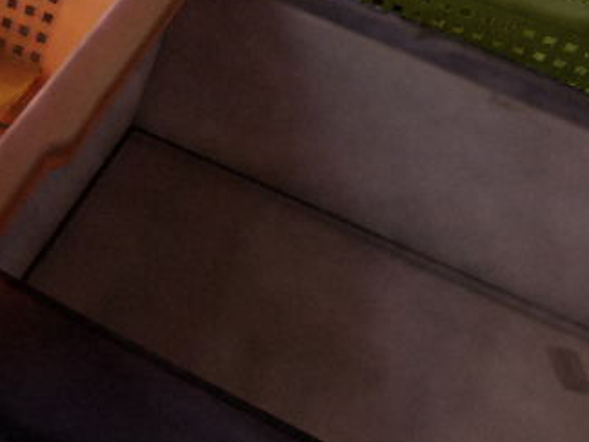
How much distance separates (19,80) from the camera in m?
0.413

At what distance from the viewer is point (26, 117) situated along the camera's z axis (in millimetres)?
254

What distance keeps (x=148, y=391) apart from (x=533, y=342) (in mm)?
253

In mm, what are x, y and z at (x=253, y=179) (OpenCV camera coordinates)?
(-21, -21, 468)

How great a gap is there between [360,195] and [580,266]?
103 mm

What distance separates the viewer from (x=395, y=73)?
0.420 m

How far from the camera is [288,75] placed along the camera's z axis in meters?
0.430

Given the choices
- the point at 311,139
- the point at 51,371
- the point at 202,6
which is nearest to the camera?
the point at 51,371

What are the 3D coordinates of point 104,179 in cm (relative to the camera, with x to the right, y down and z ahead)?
(-9.0, -1.9, 43.4)

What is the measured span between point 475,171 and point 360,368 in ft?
0.344

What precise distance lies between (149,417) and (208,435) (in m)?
0.017

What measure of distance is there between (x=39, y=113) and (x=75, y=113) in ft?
0.036

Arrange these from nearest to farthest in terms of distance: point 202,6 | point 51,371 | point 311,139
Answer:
point 51,371, point 202,6, point 311,139

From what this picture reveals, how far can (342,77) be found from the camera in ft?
1.396

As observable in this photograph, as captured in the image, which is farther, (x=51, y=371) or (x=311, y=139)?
(x=311, y=139)

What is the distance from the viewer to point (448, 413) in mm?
410

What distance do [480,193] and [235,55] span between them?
129 millimetres

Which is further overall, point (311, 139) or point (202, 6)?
point (311, 139)

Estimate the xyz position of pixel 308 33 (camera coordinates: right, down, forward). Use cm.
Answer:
(0.6, -8.4, 41.5)

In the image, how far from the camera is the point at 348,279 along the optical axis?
44.3 centimetres

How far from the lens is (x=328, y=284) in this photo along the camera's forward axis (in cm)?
43.7

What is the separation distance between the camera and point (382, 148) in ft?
1.454
